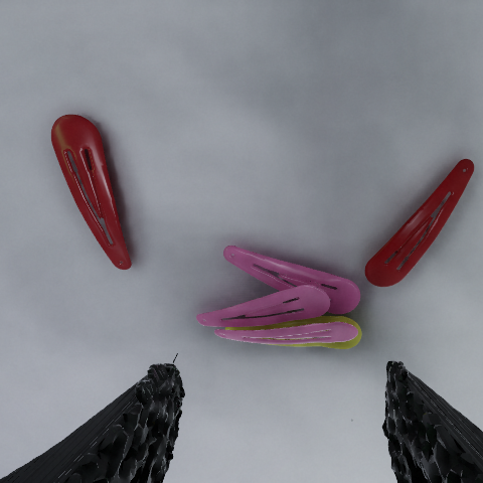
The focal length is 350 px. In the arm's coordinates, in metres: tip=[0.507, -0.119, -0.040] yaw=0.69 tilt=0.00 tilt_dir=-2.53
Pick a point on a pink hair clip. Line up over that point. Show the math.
Pink hair clip: at (258, 336)
Spot straight below the gripper: (283, 329)
Gap right in the picture ≈ -0.007 m
Gap up in the picture ≈ 0.002 m
Picture right, in the arm's axes = (cos(yaw), sin(yaw)) = (cos(0.69), sin(0.69)) = (0.771, 0.637)
Picture up, in the arm's axes = (-sin(yaw), cos(yaw)) = (-0.637, 0.771)
Move = gap right · picture right + gap up · picture up = -0.007 · (0.771, 0.637) + 0.002 · (-0.637, 0.771) = (-0.007, -0.003) m
Target = tip + move = (0.507, -0.119) + (-0.007, -0.003) = (0.500, -0.122) m
Length of the move = √((-0.007)² + (-0.003)²) = 0.008 m
Lined up before the move (within 0.02 m)? 0.008 < 0.02, so yes
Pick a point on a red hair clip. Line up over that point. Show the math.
Red hair clip: at (388, 279)
Spot straight below the gripper: (283, 329)
Gap right in the picture ≈ 0.033 m
Gap up in the picture ≈ 0.018 m
Picture right, in the arm's axes = (cos(yaw), sin(yaw)) = (cos(0.69), sin(0.69)) = (0.771, 0.637)
Picture up, in the arm's axes = (-sin(yaw), cos(yaw)) = (-0.637, 0.771)
Move = gap right · picture right + gap up · picture up = 0.033 · (0.771, 0.637) + 0.018 · (-0.637, 0.771) = (0.014, 0.035) m
Target = tip + move = (0.507, -0.119) + (0.014, 0.035) = (0.521, -0.084) m
Length of the move = √(0.014² + 0.035²) = 0.038 m
Lined up before the move (within 0.02 m)? 0.038 ≥ 0.02, so no
